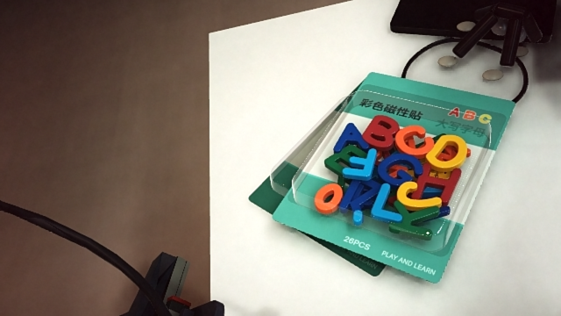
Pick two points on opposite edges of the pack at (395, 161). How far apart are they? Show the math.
Real size: about 12.7 cm
Edges: (325, 131), (475, 196)
Apparent size = sqrt((475 - 325)^2 + (196 - 131)^2) = 163 px
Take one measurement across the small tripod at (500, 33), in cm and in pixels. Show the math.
Real size: about 8.0 cm
Edges: (456, 25), (538, 41)
Apparent size = sqrt((538 - 456)^2 + (41 - 25)^2) = 84 px
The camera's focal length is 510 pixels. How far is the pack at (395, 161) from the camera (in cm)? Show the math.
Distance = focal length * real size / apparent size = 510 * 12.7 / 163 = 39.7 cm
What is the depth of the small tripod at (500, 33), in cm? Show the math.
Distance = focal length * real size / apparent size = 510 * 8.0 / 84 = 48.6 cm
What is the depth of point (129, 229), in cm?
143.5
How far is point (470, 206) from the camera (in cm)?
37.7
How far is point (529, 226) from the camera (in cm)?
38.3
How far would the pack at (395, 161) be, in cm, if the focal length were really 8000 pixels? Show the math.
Distance = focal length * real size / apparent size = 8000 * 12.7 / 163 = 623.3 cm
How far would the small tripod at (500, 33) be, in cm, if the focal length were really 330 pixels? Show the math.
Distance = focal length * real size / apparent size = 330 * 8.0 / 84 = 31.4 cm
